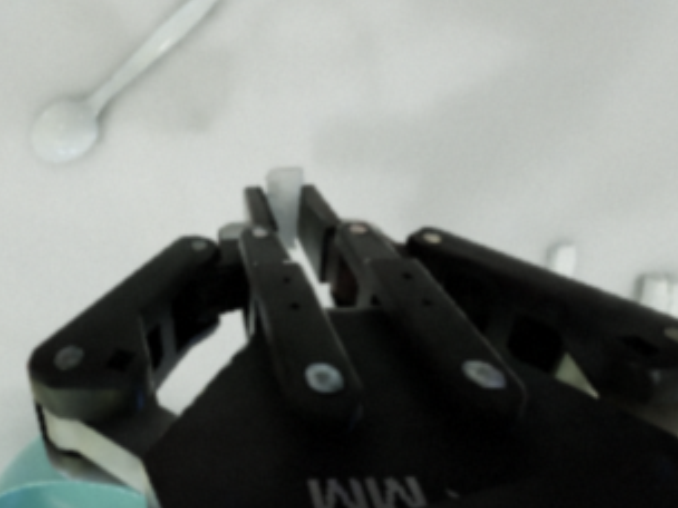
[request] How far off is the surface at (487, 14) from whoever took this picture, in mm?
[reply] 235 millimetres
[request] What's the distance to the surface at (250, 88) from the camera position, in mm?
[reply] 216 millimetres
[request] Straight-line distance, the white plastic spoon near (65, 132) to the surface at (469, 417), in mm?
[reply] 208 millimetres
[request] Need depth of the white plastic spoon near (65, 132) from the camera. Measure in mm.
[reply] 182 millimetres
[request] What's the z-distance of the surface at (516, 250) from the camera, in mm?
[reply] 330 millimetres
